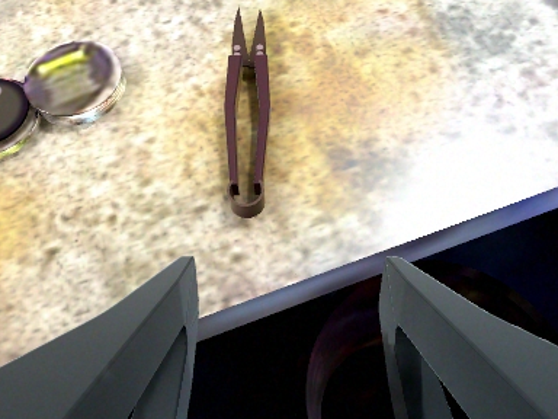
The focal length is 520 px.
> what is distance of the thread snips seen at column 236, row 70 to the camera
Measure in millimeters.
Around 217 millimeters
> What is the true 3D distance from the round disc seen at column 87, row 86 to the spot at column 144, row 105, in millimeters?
Around 24 millimeters
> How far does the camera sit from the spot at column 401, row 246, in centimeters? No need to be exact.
Around 20 centimeters
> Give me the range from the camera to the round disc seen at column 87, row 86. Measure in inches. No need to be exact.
Around 9 inches
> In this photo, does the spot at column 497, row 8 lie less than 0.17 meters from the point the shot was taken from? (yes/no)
No
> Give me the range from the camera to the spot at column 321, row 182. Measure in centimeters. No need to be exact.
Around 21 centimeters
